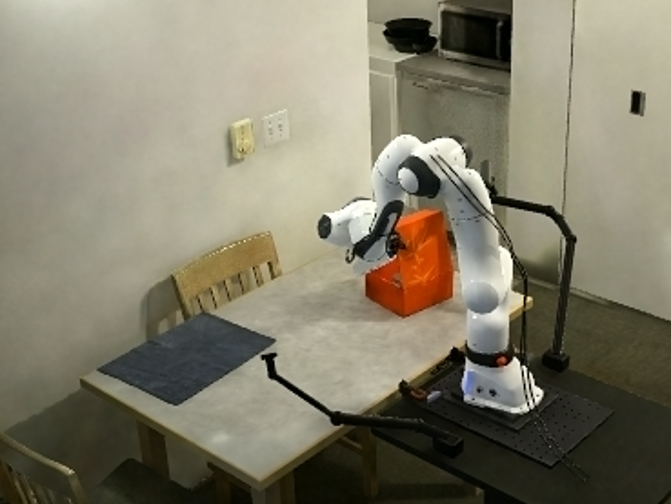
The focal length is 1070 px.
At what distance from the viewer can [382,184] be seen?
9.251 feet

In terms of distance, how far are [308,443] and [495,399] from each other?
1.662 feet

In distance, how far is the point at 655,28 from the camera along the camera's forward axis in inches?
168.17

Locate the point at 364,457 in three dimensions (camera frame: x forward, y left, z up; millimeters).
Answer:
(3681, -100, -706)

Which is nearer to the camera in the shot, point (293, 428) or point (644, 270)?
point (293, 428)

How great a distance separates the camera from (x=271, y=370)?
2511 millimetres

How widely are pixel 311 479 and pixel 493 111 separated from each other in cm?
207.3

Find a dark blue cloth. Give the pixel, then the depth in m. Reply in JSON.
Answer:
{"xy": [199, 352], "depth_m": 3.217}

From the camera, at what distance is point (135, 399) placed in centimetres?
300.8

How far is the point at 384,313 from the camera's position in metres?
3.382

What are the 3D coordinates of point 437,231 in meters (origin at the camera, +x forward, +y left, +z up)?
(3.363, -0.321, 0.063)

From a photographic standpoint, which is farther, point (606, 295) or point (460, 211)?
point (606, 295)

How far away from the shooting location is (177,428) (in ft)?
9.425

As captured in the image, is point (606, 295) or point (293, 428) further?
point (606, 295)

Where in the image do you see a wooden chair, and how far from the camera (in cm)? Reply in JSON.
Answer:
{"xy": [217, 262], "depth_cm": 352.6}

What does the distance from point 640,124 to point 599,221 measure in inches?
20.45

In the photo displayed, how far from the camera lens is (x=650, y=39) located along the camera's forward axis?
430.5 centimetres

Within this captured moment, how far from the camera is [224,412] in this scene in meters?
2.932

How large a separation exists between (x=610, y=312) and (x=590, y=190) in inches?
22.28
